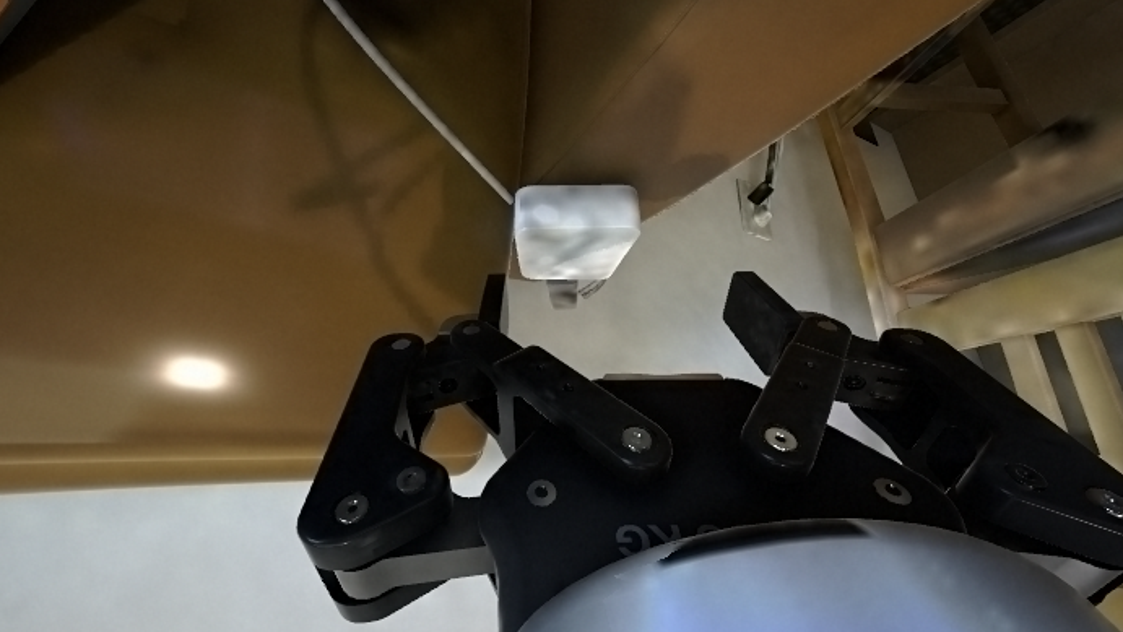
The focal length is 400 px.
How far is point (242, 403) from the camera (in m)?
0.19
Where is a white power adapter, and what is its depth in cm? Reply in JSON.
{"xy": [558, 233], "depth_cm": 22.5}
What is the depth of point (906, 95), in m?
0.74
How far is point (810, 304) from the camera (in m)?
0.70
